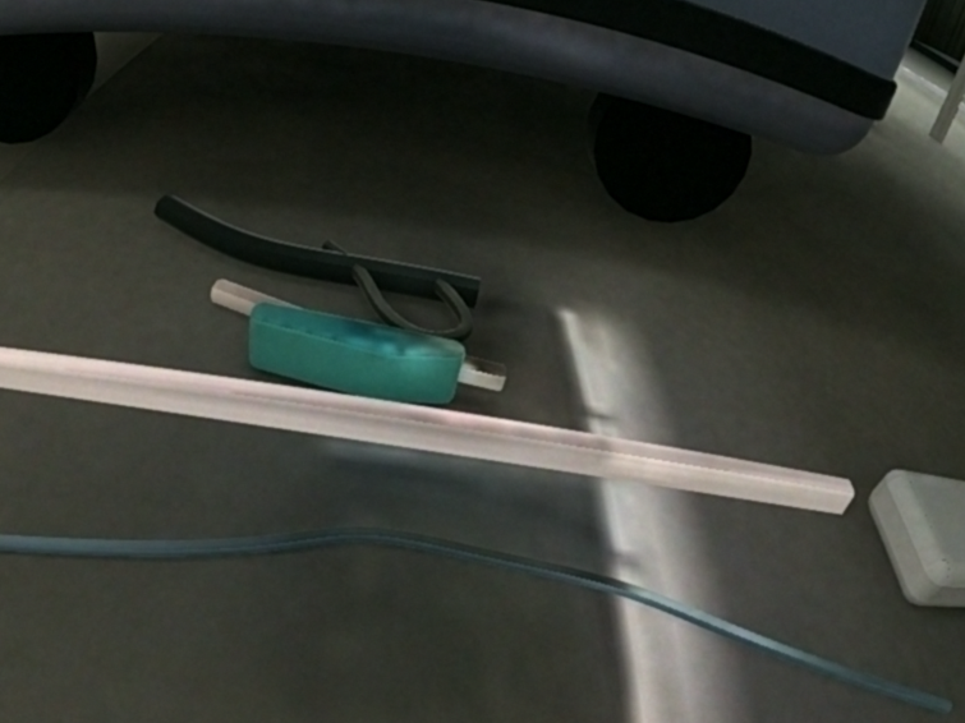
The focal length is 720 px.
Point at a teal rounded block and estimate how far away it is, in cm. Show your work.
Location: (382, 357)
Opposite edges: (249, 335), (502, 388)
Span in pixels = √((502 - 249)² + (388 - 335)²) = 258 px
Real span ≈ 11.2 cm
Distance = focal length × real span / span in pixels = 720 × 11.2 / 258 = 31.3 cm
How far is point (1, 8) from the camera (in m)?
0.33
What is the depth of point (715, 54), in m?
0.33
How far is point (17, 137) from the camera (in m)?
0.45
